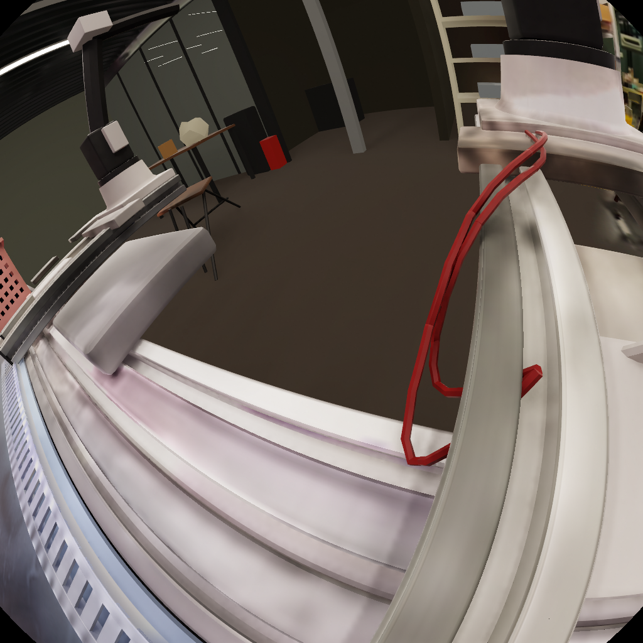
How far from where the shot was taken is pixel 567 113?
0.09 metres

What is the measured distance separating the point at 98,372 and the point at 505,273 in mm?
204

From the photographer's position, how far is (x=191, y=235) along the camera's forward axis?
0.565ft

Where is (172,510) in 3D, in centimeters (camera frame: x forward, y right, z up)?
(7.7, -5.0, -6.4)

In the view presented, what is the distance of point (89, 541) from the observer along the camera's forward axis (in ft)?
0.22

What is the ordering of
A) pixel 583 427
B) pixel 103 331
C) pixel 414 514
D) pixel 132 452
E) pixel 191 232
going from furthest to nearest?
pixel 191 232 > pixel 103 331 > pixel 132 452 > pixel 414 514 > pixel 583 427

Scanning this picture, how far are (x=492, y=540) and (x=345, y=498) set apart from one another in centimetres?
4.7

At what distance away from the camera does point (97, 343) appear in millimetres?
124

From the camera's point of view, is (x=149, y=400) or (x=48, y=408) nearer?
(x=149, y=400)

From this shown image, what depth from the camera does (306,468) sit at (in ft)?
0.26

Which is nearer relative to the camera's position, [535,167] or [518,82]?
[535,167]

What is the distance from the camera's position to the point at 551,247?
61 millimetres

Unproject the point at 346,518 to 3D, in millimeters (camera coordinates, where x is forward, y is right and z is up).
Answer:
(65, 6, -51)

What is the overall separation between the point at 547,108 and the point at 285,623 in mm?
238

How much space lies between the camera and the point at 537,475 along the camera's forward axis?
38 mm

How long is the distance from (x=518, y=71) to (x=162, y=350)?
0.826ft

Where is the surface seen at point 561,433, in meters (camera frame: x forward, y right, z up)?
(0.035, 0.039, -0.018)

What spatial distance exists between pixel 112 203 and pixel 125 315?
0.33 m

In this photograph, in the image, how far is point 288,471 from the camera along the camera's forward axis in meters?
0.08

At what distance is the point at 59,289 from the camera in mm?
259

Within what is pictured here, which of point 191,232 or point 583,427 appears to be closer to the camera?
point 583,427

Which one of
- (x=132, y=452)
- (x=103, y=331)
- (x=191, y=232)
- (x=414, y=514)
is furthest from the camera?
(x=191, y=232)
